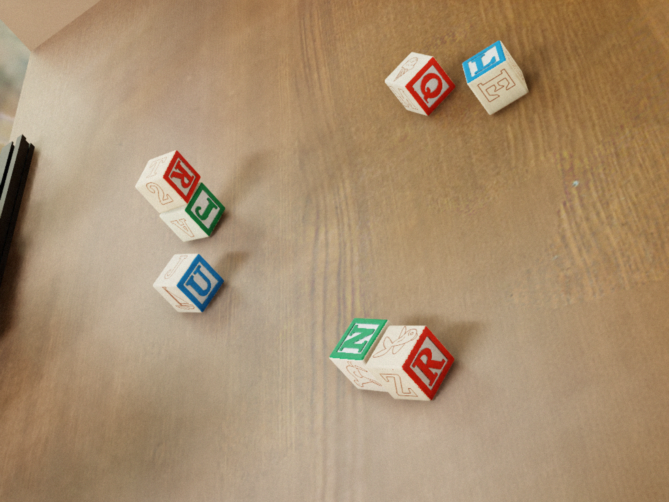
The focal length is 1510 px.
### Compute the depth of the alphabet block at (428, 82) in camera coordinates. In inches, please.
About 41.1 inches.

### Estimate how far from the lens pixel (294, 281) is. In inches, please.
About 39.6 inches.

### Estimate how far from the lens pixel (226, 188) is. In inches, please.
About 46.0 inches.

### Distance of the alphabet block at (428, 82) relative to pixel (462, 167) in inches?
About 3.7 inches.

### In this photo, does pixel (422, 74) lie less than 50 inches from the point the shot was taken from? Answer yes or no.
Yes.

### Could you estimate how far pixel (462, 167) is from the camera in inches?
About 38.4 inches.

